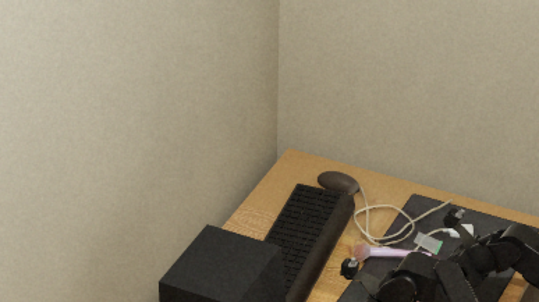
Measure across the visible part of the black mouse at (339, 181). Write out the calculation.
Real size ≈ 9.2 cm
Opposite edges: (317, 177), (360, 186)
Apparent size = √((360 - 317)² + (186 - 177)²) = 44 px
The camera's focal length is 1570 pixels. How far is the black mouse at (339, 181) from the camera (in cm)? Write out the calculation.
Depth = focal length · real size / apparent size = 1570 · 9.2 / 44 = 328.3 cm
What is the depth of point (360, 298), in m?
2.96
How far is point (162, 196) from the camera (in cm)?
290.2
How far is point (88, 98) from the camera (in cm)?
253.3
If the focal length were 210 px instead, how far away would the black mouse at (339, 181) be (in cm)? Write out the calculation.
Depth = focal length · real size / apparent size = 210 · 9.2 / 44 = 43.9 cm
